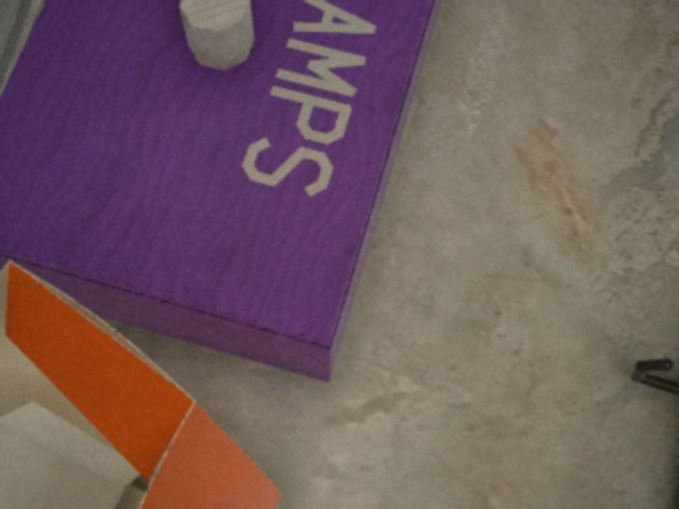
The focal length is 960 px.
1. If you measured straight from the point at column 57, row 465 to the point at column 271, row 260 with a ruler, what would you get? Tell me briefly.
I get 8.6 centimetres.
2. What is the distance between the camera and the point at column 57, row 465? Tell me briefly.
Around 23.9 centimetres.
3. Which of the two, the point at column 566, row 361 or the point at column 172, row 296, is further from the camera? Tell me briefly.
The point at column 566, row 361 is deeper.
